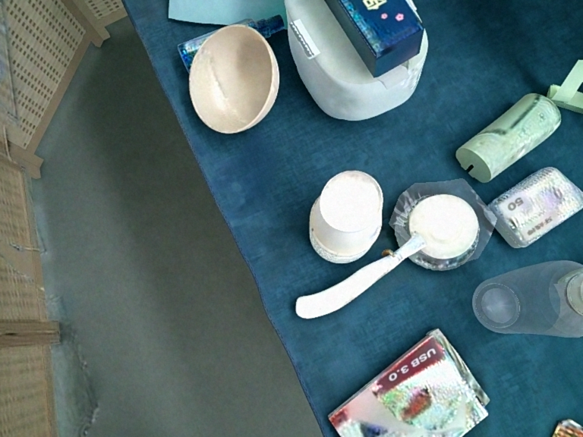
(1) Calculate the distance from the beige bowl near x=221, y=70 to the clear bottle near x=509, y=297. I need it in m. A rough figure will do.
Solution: 0.39 m
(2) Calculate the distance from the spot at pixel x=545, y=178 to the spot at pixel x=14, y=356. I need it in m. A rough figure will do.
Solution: 1.15 m
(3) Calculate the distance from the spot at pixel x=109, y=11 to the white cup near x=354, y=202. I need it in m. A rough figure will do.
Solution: 1.35 m
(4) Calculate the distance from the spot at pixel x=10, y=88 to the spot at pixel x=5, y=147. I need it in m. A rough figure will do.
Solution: 0.16 m
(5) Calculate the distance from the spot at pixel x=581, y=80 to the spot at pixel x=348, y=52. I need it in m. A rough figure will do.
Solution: 0.27 m
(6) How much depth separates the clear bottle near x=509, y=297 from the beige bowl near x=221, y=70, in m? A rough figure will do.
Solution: 0.15 m
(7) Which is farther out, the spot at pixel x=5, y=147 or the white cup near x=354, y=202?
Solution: the spot at pixel x=5, y=147
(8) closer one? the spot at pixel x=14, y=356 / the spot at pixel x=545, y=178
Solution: the spot at pixel x=545, y=178
